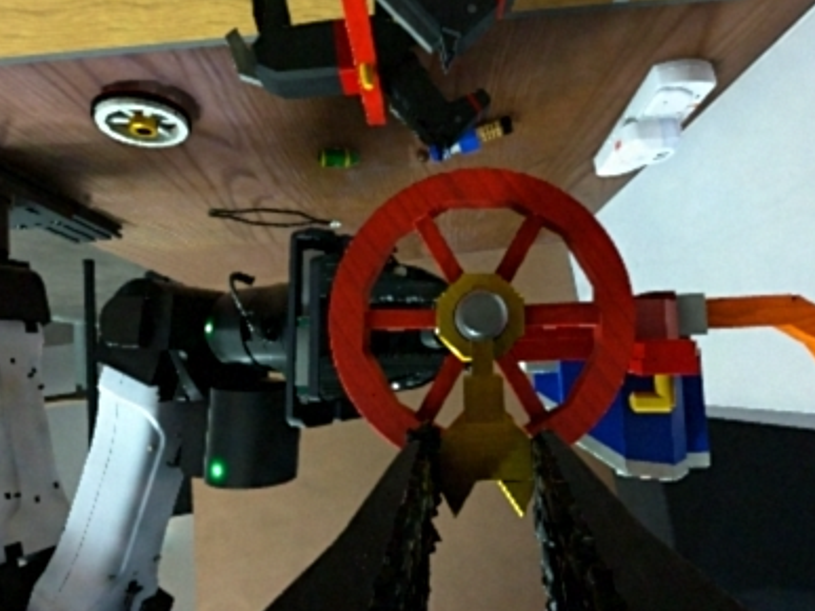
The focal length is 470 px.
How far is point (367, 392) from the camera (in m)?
0.111
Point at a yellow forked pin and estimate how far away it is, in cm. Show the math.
Position in the image: (485, 422)
Edges: (446, 429), (521, 426)
Span in pixels = √((521 - 446)² + (429 - 426)²) = 75 px
Real span ≈ 1.5 cm
Distance = focal length · real span / span in pixels = 470 · 1.5 / 75 = 9.4 cm
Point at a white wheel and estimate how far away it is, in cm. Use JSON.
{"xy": [142, 116], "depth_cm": 39.5}
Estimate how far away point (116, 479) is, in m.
0.317
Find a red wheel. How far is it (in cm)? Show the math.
Position in the image: (611, 296)
Edges: (330, 310), (633, 302)
Span in pixels = √((633 - 330)² + (310 - 302)²) = 303 px
Real span ≈ 7.1 cm
Distance = focal length · real span / span in pixels = 470 · 7.1 / 303 = 11.0 cm
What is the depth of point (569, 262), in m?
1.073
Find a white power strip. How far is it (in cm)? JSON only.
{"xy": [706, 81], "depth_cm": 45.4}
